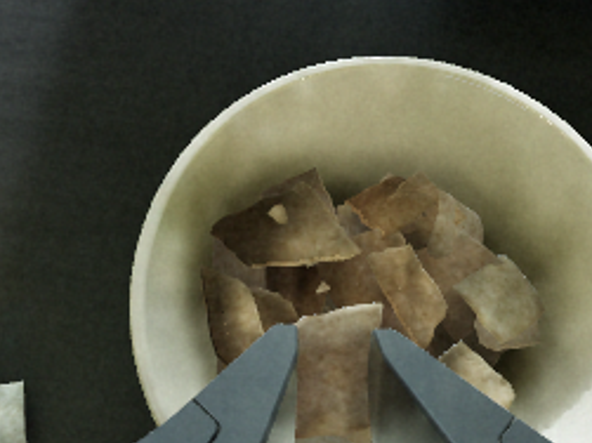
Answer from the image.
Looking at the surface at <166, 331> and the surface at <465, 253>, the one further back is the surface at <465, 253>.
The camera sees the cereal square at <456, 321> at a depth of 16.4 cm.
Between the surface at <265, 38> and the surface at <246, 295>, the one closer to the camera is the surface at <246, 295>.
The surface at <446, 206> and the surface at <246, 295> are 5.8 cm apart.
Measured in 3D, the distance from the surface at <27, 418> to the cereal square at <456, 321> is 13.0 cm.
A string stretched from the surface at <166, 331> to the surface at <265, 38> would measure 12.6 cm.
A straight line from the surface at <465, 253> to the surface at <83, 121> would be 13.5 cm long.
